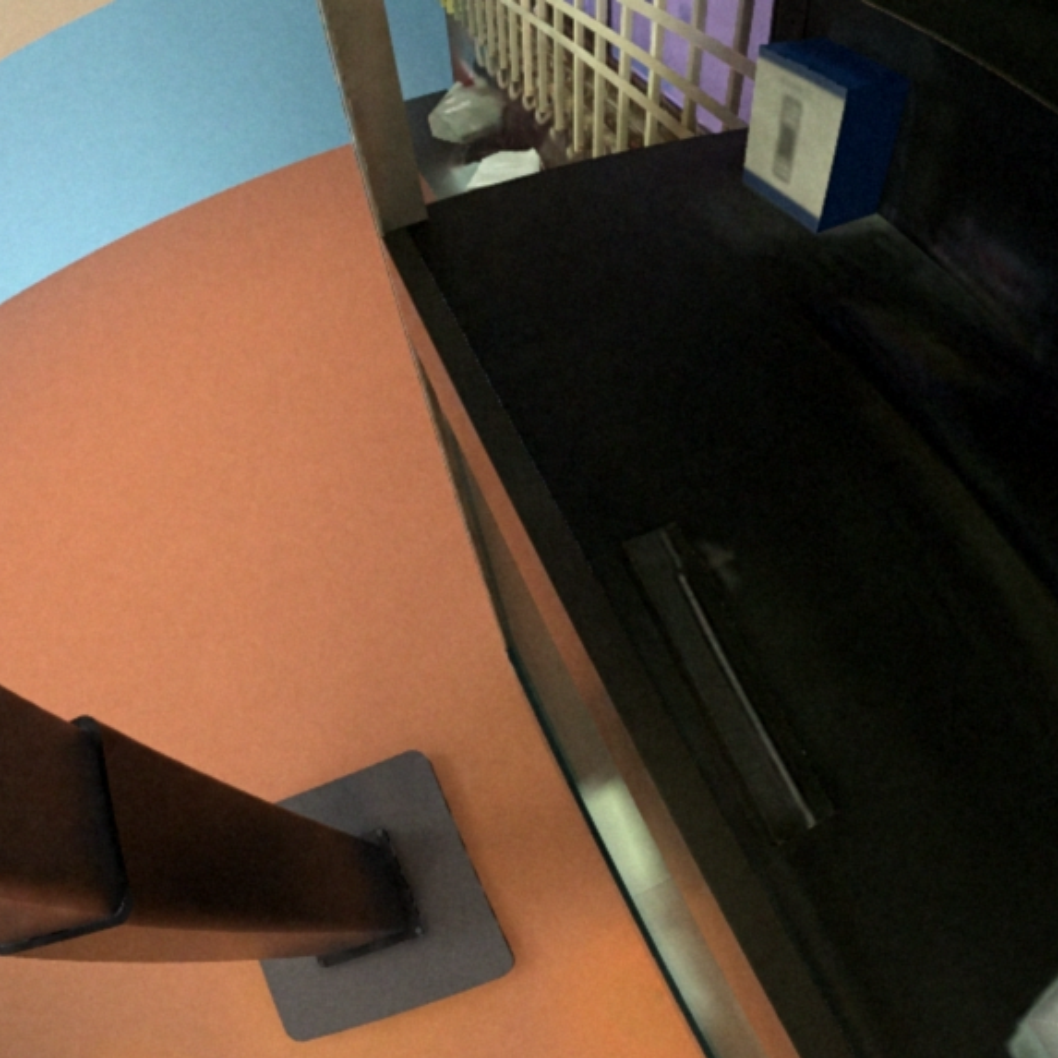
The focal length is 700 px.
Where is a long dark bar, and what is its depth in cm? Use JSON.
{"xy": [780, 796], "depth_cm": 22.7}
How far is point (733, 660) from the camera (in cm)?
25.5
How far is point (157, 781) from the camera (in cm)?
47.0
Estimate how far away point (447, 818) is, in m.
1.088
